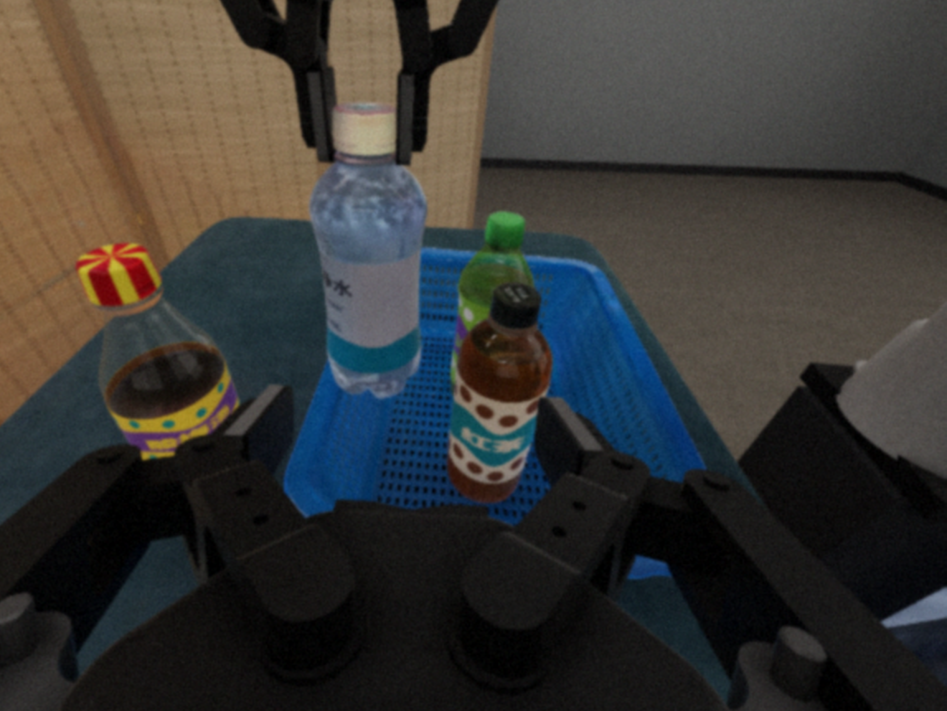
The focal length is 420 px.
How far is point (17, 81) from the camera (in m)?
0.802
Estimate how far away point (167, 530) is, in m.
0.096
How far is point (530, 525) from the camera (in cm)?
7.1
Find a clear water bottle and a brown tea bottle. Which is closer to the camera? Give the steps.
Clear water bottle: at (378, 297), depth ≈ 21.7 cm
Brown tea bottle: at (487, 400), depth ≈ 27.0 cm
Comparison: 21.7 < 27.0
Answer: clear water bottle
